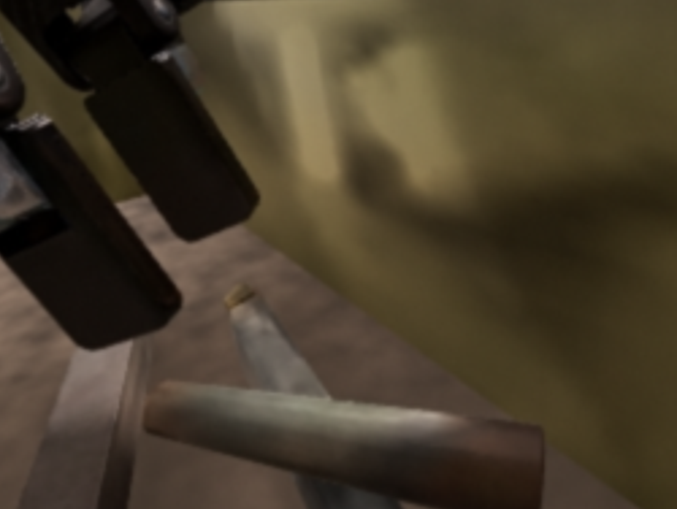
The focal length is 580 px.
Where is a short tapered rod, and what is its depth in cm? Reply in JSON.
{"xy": [467, 480], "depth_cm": 12.0}
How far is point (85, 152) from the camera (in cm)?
39.0
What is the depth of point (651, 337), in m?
0.132
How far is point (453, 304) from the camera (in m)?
0.194
